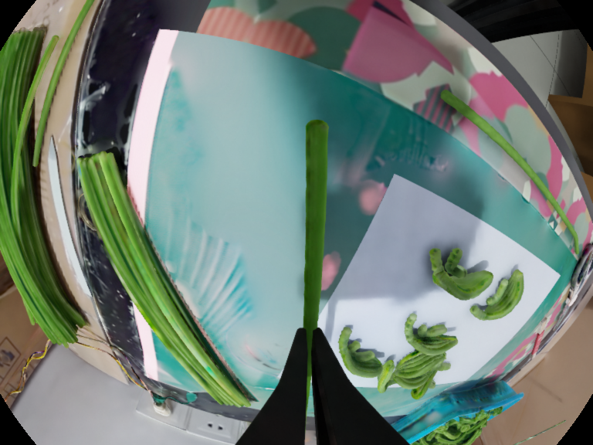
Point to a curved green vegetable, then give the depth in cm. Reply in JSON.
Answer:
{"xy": [508, 297], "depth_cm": 14.2}

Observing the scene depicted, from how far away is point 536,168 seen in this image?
4.25 inches

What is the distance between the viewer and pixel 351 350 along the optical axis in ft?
0.55

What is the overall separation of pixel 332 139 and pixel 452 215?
0.09 m

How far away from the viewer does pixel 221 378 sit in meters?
0.19

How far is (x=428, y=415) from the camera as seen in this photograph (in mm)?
234

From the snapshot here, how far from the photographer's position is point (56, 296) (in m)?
0.14

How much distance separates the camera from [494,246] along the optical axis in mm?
135

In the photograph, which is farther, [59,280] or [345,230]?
[59,280]

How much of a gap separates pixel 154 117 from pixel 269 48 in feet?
0.23

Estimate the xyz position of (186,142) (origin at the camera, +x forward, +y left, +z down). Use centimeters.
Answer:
(10.9, 5.7, -4.2)

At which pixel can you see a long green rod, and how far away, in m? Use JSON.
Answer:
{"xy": [316, 236], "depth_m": 0.067}

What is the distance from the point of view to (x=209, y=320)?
164mm

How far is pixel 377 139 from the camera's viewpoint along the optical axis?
10.8 cm

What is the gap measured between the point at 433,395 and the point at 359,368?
24.1 cm

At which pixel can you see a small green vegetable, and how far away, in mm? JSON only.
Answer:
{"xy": [365, 357], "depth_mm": 170}

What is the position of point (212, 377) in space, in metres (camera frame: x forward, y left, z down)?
(0.188, 0.083, 0.153)

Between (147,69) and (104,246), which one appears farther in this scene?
(104,246)

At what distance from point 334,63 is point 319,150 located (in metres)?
0.07

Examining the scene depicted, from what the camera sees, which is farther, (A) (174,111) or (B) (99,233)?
(B) (99,233)
